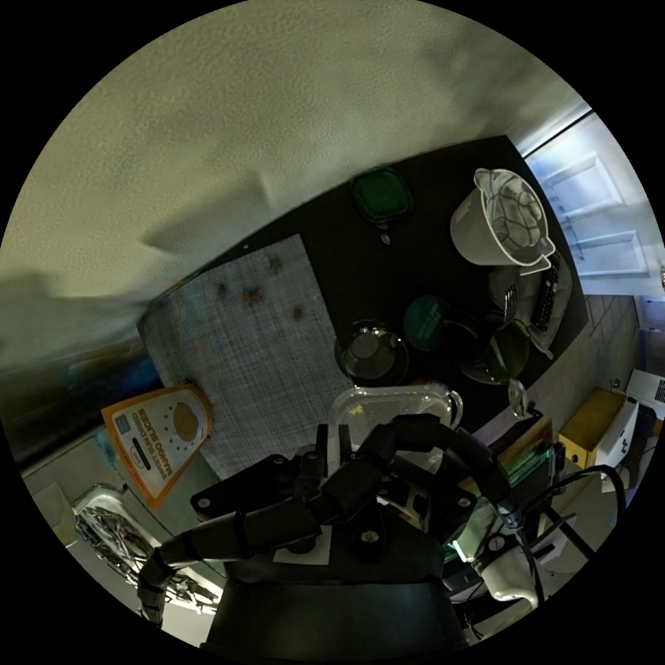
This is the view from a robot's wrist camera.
hand-cam up/down offset from the tool axis to the green square container lid seen at [380, 200] (centimeters) = 26 up
the black remote control seen at [546, 293] horizontal side vs hand = right
L/R of the silver spoon seen at [521, 411] w.r.t. gripper = right
the round green lid seen at [426, 324] vert. offset from the gripper axis, wrist cam (centimeters) = 6 up
gripper-frame in-plane fingertip move to the translucent plastic pitcher seen at [486, 245] (centimeters) = 20 to the right and 18 up
the white striped towel seen at [508, 221] vertical alignment error from the gripper's centerline, hand camera (centimeters) = 23 up
